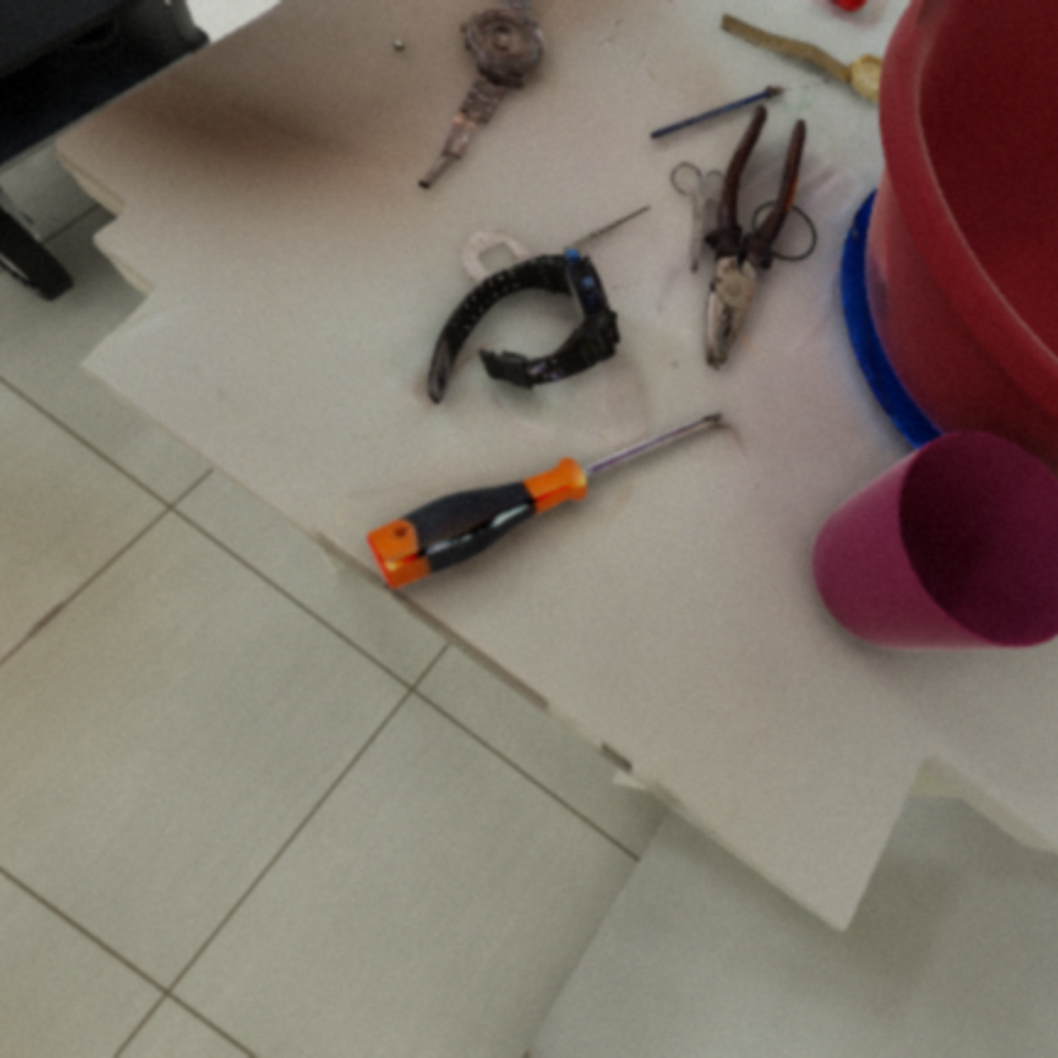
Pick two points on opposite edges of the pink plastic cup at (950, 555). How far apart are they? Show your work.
True span ≈ 10.2 cm
Edges: (950, 434), (950, 650)
Span in pixels = 650 - 434 = 216 px
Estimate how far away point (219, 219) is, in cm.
34.9
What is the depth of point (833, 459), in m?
0.397
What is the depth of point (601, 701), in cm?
32.5
